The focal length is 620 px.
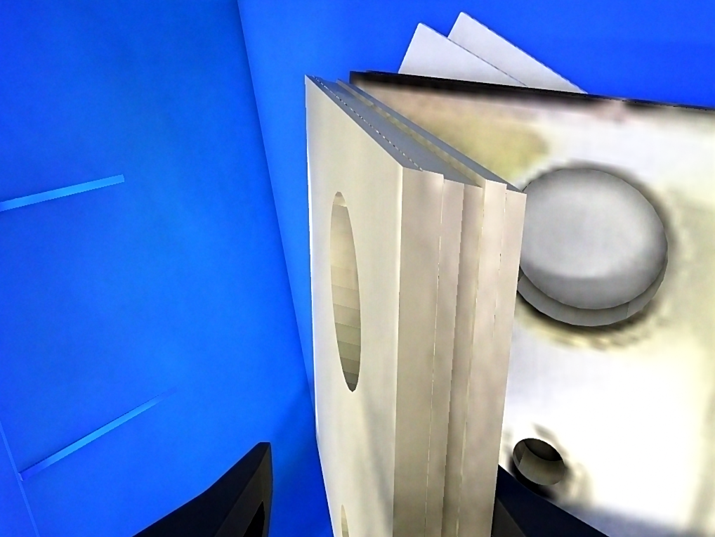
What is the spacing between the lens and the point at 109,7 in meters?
0.243

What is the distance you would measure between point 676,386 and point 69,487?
0.738ft

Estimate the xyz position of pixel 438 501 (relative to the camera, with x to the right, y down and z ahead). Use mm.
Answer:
(16, 45, 121)

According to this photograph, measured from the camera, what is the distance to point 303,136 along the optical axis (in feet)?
0.970

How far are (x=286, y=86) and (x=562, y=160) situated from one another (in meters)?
0.142

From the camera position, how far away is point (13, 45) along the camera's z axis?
0.710 feet

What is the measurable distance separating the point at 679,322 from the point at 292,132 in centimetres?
18.6

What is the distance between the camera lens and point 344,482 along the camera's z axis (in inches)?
7.97

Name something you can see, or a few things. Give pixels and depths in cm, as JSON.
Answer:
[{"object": "white rectangular sheet", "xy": [479, 33], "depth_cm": 22.9}]

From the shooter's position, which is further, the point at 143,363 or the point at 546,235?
the point at 143,363

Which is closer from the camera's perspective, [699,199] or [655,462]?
[699,199]

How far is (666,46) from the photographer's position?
0.656ft

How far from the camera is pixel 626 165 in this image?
0.194m

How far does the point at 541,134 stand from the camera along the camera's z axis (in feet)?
0.677

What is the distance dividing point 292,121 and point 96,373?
0.142 m

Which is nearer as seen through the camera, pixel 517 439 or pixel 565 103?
pixel 565 103

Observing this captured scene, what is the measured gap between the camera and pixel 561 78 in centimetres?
21.8

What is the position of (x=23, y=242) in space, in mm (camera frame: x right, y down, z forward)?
(-119, -9, 223)
